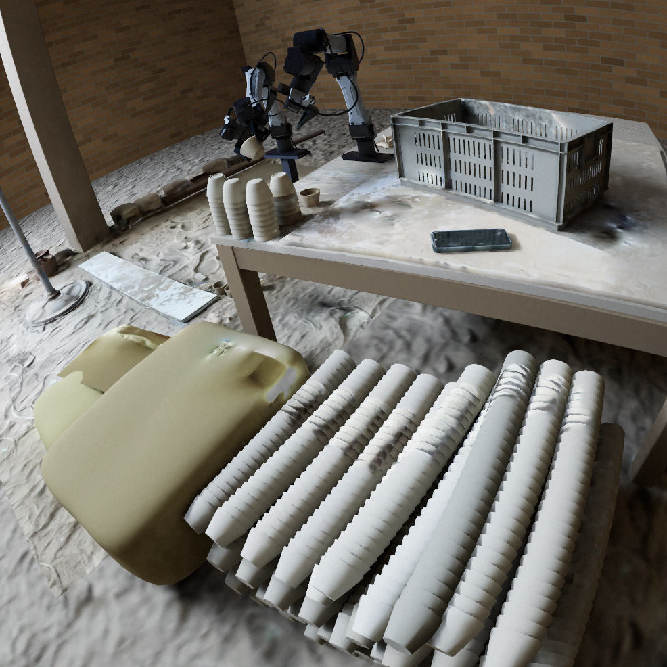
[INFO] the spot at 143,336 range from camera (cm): 124.8
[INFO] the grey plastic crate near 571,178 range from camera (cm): 82.2
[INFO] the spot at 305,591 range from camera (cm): 68.7
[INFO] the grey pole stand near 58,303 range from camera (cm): 200.1
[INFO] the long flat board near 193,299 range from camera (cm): 182.1
